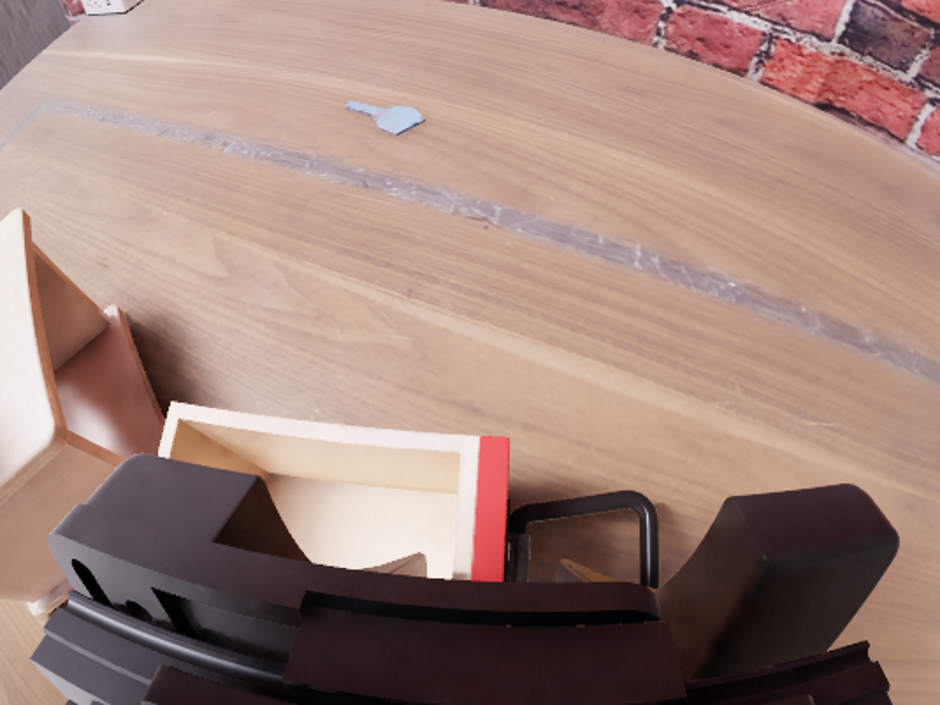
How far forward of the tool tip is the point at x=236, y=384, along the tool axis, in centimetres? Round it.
11 centimetres ahead.

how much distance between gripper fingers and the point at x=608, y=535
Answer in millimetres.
It measures 94 millimetres.

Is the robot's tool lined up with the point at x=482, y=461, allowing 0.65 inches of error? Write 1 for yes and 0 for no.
0

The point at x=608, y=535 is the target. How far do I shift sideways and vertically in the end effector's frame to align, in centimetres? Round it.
Shift 5 centimetres right and 5 centimetres down.

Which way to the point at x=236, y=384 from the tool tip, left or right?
For the point at x=236, y=384, it's left.

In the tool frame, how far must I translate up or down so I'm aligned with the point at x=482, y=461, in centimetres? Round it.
Move 3 centimetres up.

